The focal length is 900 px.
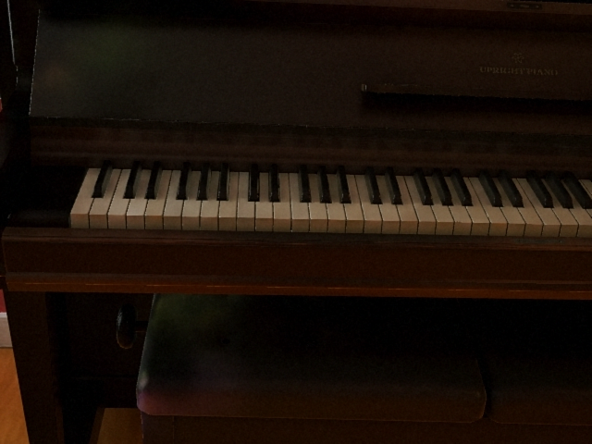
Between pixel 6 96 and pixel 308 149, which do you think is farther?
pixel 6 96

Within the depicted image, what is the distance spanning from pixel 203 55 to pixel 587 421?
77.3 cm

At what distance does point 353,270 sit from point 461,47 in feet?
1.246

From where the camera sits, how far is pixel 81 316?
1.747 meters

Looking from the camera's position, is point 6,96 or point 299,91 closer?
point 299,91

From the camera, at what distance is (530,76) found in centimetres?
130.1

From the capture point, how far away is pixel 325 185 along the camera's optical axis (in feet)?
4.021

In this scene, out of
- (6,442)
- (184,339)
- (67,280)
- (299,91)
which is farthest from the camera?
(6,442)

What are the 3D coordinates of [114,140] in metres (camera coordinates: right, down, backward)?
(-0.254, -0.115, -1.266)

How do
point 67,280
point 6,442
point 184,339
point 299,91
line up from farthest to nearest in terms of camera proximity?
point 6,442, point 184,339, point 299,91, point 67,280

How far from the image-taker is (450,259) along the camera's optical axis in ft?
3.833

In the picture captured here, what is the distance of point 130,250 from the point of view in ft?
3.758

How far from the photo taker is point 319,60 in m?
1.289

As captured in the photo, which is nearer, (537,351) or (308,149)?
(308,149)

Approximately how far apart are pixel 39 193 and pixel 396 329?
1.901 ft

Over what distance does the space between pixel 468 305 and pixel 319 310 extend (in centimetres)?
25.3

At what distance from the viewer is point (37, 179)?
4.034 ft

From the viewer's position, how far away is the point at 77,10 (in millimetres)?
1285

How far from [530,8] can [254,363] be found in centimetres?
64.3

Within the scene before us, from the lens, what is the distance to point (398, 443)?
1368 mm

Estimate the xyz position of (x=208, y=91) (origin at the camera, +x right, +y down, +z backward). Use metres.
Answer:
(-0.123, -0.183, -1.268)

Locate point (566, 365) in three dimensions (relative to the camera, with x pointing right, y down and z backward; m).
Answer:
(0.405, 0.216, -1.355)

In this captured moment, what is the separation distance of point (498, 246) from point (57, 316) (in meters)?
0.879
